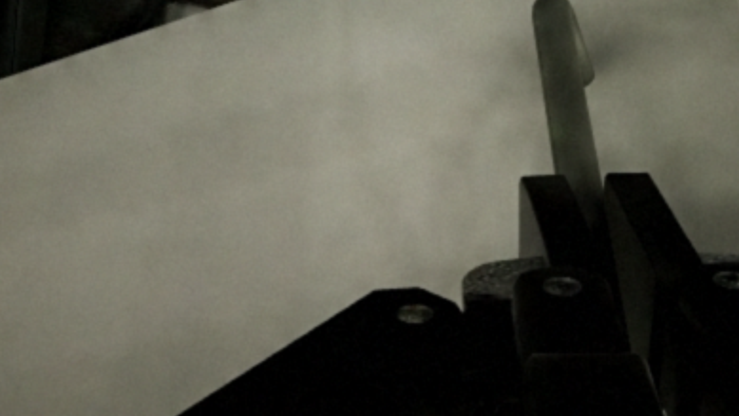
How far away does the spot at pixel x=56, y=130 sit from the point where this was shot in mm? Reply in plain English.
Depth: 299 millimetres.

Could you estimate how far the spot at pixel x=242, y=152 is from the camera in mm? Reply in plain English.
258 millimetres from the camera.

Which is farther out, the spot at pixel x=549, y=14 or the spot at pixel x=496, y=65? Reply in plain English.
The more distant is the spot at pixel x=496, y=65.

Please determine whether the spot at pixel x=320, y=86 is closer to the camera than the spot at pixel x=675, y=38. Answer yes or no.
No

